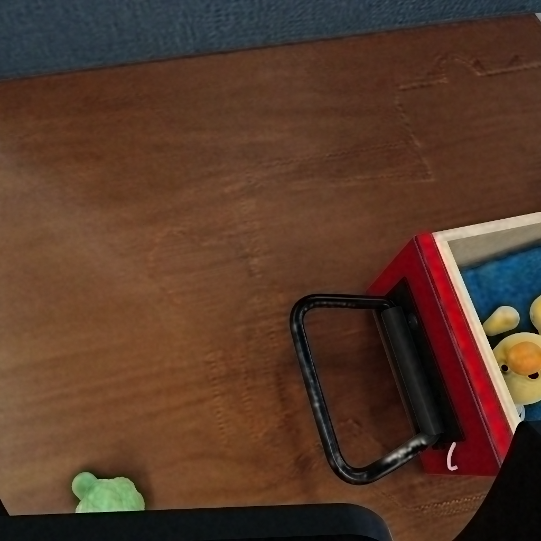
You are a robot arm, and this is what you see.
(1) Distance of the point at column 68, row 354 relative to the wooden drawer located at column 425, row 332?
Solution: 20.2 cm
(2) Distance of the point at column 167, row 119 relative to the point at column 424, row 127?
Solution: 19.6 cm
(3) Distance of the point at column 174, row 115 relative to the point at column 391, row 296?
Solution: 20.7 cm
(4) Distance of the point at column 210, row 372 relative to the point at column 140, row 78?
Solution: 22.8 cm
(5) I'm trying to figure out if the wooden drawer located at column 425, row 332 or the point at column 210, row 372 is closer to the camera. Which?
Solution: the wooden drawer located at column 425, row 332
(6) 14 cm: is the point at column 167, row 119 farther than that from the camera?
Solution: yes
